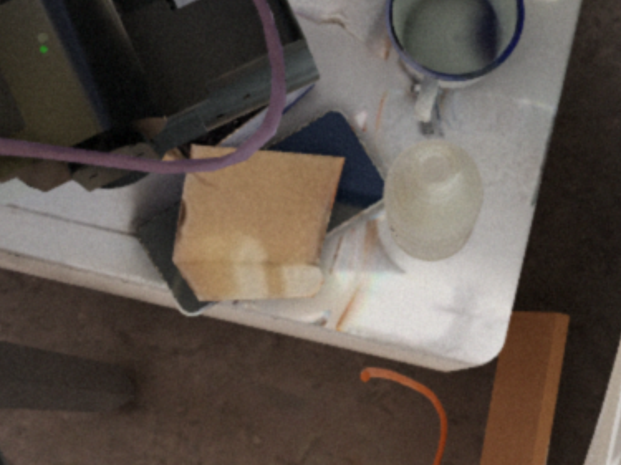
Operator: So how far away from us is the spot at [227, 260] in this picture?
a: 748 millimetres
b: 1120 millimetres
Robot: b
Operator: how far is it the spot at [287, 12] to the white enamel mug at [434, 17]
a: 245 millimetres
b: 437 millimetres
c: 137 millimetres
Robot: b
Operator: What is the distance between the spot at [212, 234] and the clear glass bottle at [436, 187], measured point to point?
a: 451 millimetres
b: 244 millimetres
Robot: b
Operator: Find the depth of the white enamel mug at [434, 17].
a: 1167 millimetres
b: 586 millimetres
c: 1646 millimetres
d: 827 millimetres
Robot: a
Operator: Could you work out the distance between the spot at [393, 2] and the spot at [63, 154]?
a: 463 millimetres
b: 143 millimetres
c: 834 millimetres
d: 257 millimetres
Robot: a
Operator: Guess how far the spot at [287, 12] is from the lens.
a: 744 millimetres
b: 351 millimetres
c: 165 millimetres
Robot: a
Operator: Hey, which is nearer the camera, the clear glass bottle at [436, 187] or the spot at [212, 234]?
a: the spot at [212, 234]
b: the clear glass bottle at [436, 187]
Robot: b
